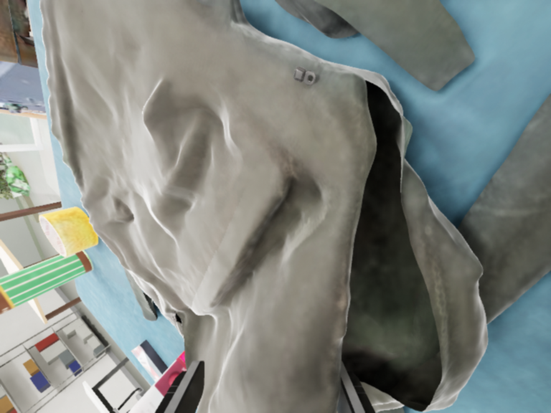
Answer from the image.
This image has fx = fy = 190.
Please say if the yellow tape roll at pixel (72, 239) is on the left or right of the tool. Left.
Robot, how far are your fingertips from point (377, 312)? 3.6 inches.
Horizontal and vertical move so the jaws point at point (64, 218)? Left: 15.0 inches, up: 3.8 inches.
How far should I advance the hand so its fingertips are level with the yellow tape roll? 8.4 inches.
Is point (355, 312) less than 6 inches from where the fingers end? Yes.
How far does the arm still need to advance before the fingertips are even with point (64, 218)? 8.4 inches.
I'm the arm. In my wrist camera, how far is the yellow tape roll above or below where I'm pointing? Up: 2.3 inches.
